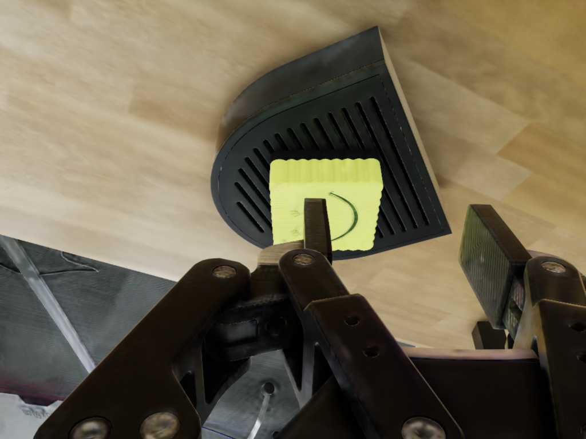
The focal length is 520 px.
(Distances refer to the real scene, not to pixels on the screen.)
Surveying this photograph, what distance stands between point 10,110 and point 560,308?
10.37 inches

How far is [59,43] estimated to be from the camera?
9.20 inches

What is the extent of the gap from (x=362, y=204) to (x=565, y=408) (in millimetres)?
163

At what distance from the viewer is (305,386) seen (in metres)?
0.110

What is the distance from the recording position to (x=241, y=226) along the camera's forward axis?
0.283 m

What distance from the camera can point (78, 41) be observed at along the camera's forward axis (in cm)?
23.3

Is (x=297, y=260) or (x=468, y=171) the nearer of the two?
(x=297, y=260)

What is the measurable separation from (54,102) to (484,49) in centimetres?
20.8

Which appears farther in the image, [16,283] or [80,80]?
[16,283]

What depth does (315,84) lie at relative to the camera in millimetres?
217

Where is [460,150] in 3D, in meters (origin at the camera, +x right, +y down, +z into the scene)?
(0.091, -0.038, 0.282)

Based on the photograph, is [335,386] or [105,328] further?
[105,328]

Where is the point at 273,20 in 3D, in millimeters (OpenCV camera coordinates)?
(-8, -87, 225)

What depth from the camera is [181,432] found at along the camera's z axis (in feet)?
0.255

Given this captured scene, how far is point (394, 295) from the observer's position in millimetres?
396

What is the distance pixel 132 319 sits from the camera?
6.260ft

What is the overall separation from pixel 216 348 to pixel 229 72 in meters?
0.160
